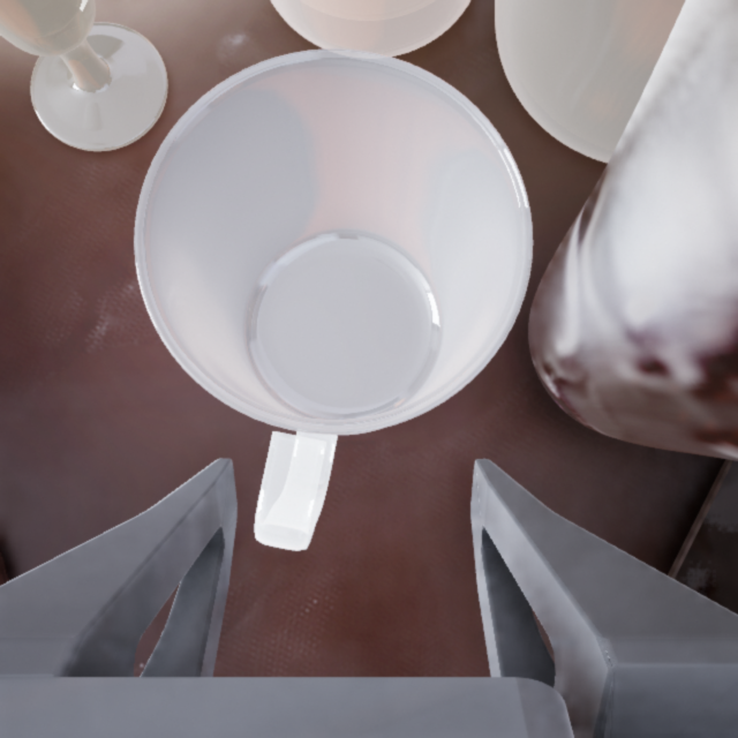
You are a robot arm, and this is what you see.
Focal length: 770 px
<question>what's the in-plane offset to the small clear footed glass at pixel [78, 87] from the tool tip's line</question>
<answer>You'd go 8.3 cm to the left and 5.9 cm up.</answer>
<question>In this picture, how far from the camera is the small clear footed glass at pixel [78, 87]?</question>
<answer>That's 22.8 cm.</answer>
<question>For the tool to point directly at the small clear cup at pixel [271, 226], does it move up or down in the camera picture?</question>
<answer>Shift up.</answer>
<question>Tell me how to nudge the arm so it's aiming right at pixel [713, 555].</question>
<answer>9.9 cm to the right and 5.2 cm down should do it.</answer>
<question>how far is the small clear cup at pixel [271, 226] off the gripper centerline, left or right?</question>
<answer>Probably 2.3 cm to the left.</answer>
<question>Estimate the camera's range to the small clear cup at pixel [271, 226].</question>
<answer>Roughly 20.5 cm.</answer>
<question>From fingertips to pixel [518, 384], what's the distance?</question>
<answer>Estimated at 8.4 cm.</answer>
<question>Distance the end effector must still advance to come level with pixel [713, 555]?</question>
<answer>Around 3.4 cm to go.</answer>
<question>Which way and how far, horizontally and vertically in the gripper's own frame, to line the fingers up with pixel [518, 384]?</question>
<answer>The alignment correction needed for pixel [518, 384] in the tool frame is 4.7 cm to the right and 1.7 cm down.</answer>
